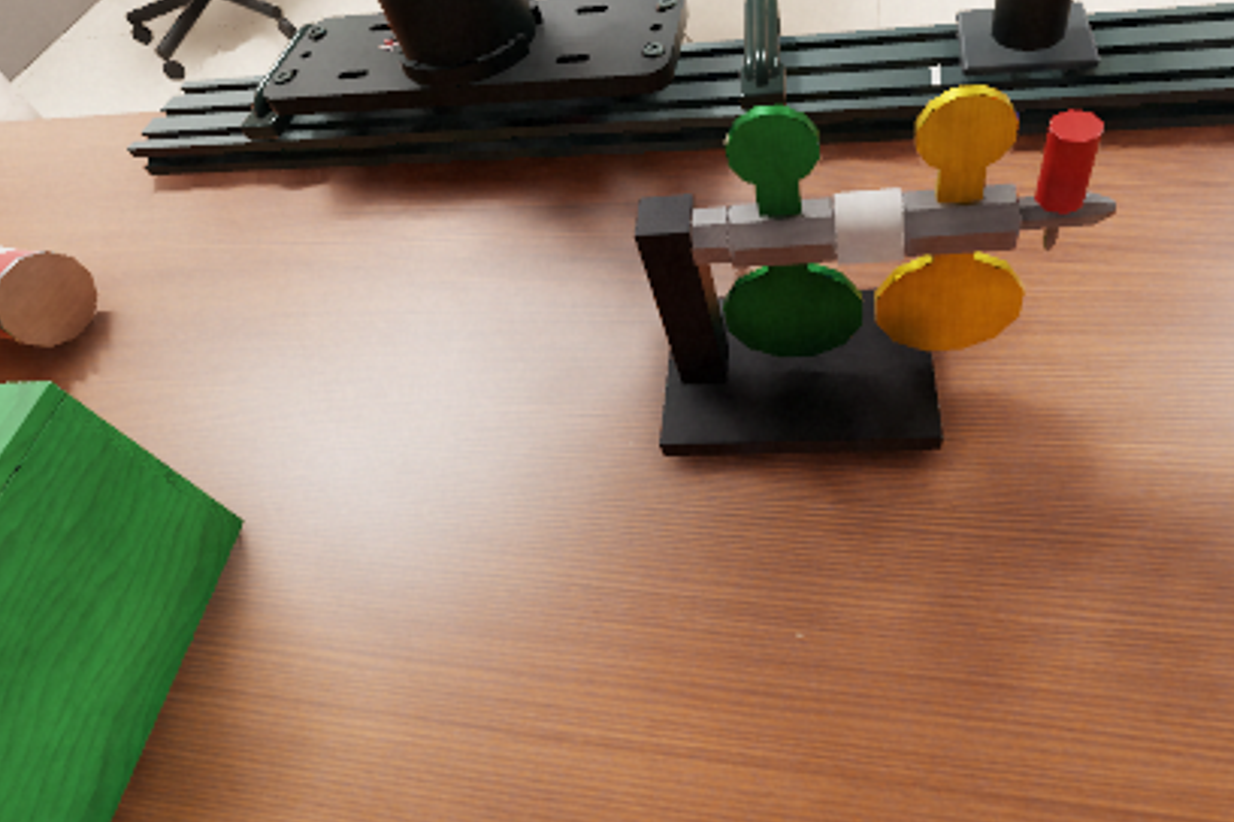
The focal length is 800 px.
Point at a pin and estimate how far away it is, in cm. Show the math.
Position in the image: (1072, 137)
Edge pixels: (1055, 211), (1080, 112)
Span in pixels = √((1080 − 1055)² + (211 − 112)²) = 102 px
Actual span ≈ 2.6 cm
Depth = focal length × actual span / span in pixels = 800 × 2.6 / 102 = 20.4 cm
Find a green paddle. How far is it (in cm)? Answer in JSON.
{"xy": [757, 140], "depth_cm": 20.4}
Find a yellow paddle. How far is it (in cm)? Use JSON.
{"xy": [917, 300], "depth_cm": 24.8}
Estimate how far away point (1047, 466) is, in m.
0.250
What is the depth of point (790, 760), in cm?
21.1
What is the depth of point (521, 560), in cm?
26.0
